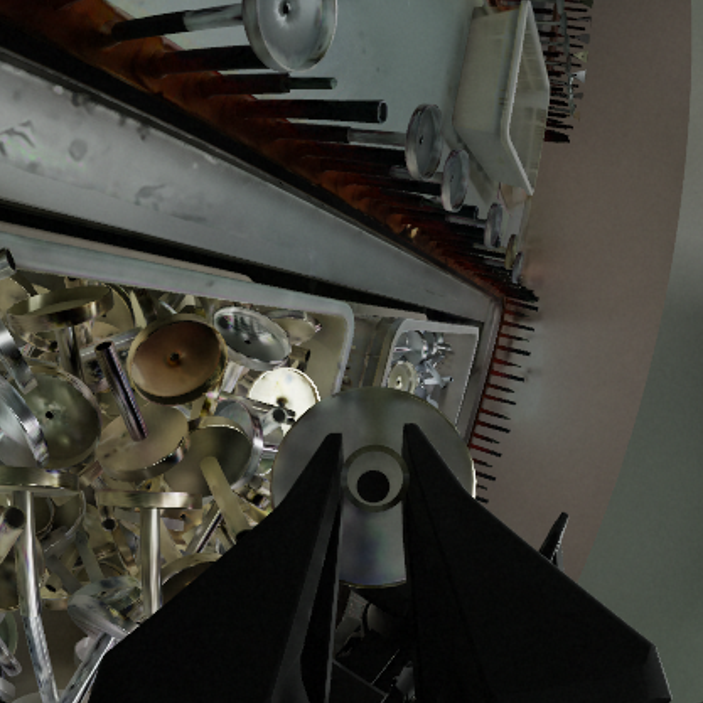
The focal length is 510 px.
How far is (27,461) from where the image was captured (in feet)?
0.745

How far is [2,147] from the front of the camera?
25.7cm

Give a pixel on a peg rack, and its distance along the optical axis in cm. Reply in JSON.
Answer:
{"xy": [142, 63], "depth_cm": 30.1}

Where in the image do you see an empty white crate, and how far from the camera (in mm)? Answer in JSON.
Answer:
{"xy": [511, 69], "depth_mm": 881}

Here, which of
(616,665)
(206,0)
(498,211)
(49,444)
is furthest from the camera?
(498,211)

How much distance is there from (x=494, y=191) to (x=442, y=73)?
0.655 m

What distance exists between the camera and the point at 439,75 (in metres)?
0.852

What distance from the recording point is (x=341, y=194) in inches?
24.05

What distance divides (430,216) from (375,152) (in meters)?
0.277

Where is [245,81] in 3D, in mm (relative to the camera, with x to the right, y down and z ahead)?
(-81, -199, 335)

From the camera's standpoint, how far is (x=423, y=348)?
0.819 meters

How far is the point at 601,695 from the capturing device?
36mm

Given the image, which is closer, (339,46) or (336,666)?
(336,666)

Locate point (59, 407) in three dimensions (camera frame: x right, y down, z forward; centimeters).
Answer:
(-16.5, 3.4, 25.6)

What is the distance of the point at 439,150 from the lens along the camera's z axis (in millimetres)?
416

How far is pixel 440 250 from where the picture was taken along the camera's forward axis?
3.329 ft

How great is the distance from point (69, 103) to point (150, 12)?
0.105m

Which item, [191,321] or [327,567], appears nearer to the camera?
[327,567]

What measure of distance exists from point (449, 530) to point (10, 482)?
0.734 feet
